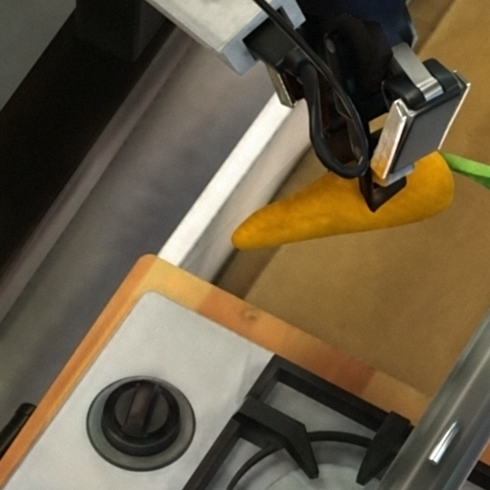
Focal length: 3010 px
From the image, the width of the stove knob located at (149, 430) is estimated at 4 cm.
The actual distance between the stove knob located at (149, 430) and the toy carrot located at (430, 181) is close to 17 cm.
